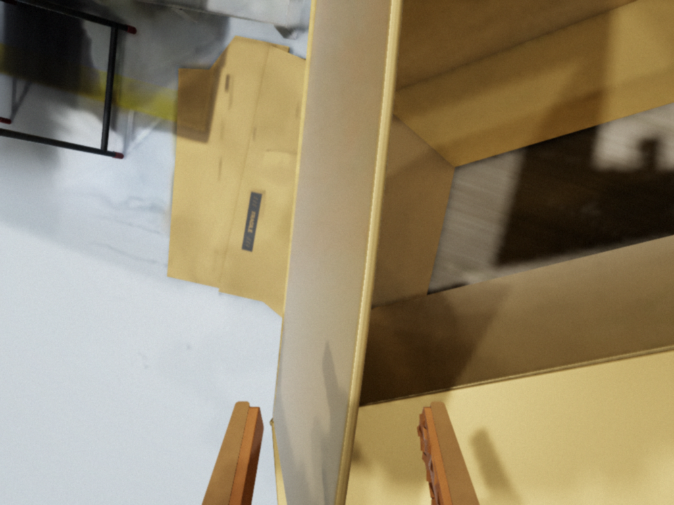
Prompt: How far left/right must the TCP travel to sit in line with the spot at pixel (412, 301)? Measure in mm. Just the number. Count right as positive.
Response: +95

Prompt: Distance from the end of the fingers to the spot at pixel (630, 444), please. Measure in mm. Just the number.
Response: 171

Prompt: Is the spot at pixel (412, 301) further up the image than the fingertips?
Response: yes

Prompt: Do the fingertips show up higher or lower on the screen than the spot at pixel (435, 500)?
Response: higher

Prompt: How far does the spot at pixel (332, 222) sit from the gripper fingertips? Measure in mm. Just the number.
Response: 69

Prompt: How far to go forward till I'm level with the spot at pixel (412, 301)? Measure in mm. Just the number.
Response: 284

